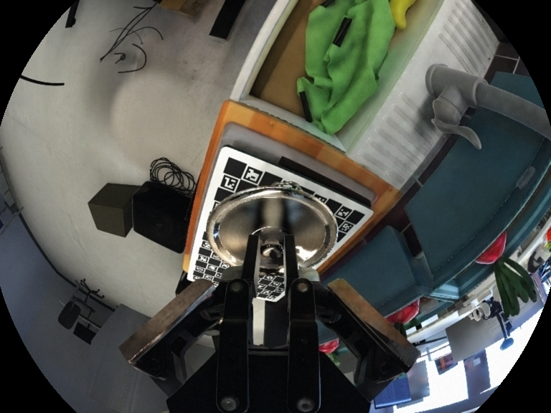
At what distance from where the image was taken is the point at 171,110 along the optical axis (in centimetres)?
70.7

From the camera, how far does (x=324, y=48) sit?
20.9cm

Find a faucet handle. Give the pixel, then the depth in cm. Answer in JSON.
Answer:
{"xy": [450, 117], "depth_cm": 12.8}

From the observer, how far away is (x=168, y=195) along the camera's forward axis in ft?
2.996

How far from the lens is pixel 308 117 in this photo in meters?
0.272

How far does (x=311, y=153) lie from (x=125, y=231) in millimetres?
1166

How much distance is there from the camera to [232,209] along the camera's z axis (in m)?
0.128

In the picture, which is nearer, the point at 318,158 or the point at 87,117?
the point at 318,158

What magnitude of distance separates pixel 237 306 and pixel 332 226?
8.4cm

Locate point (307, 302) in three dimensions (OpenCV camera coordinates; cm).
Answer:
(1.5, 4.5, 8.5)

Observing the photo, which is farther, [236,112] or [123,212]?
[123,212]

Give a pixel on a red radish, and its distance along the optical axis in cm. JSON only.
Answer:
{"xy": [488, 257], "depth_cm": 10.6}

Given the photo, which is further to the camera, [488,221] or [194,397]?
[488,221]

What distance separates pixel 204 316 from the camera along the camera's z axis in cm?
9.2

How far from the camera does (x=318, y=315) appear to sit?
9.2 centimetres

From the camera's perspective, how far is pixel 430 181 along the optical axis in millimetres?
182

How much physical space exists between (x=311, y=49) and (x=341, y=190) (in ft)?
0.666

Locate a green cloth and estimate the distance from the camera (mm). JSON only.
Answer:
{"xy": [348, 29], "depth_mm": 177}

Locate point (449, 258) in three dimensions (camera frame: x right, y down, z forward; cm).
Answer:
(15.9, 4.7, 12.7)

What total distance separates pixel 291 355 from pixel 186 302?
0.172 ft
